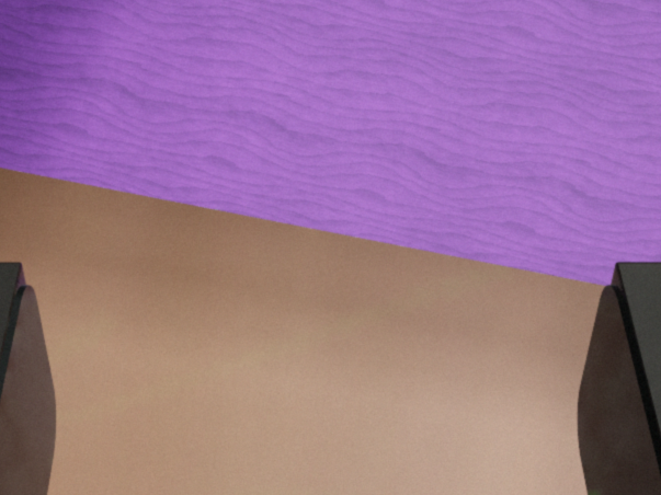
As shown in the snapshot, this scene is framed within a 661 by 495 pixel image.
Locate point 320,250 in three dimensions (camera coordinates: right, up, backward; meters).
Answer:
(-0.005, -0.001, -0.630)

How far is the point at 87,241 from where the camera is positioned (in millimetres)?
630

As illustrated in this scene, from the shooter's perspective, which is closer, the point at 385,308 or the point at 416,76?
the point at 416,76

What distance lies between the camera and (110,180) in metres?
0.554

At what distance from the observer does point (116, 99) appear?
55.2cm

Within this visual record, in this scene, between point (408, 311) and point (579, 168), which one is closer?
point (579, 168)

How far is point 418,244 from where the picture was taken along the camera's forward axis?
1.823ft

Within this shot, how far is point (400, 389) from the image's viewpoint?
2.078 feet

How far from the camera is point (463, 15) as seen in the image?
1.804 ft

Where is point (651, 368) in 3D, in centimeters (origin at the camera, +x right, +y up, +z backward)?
(2.6, -1.0, -10.8)

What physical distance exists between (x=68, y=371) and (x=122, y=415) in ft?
0.110

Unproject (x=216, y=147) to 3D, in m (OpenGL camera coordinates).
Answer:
(-0.048, 0.042, -0.554)

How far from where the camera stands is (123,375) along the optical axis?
63.3cm

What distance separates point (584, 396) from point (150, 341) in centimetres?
51.9

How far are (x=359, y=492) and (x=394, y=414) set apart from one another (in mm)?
41

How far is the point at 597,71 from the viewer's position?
0.551 m

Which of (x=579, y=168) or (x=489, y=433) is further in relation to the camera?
(x=489, y=433)

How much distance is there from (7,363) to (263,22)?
455 mm

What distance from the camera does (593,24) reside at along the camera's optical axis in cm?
55.0

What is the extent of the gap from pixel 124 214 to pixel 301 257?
88 mm

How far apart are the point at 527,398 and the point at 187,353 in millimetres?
164
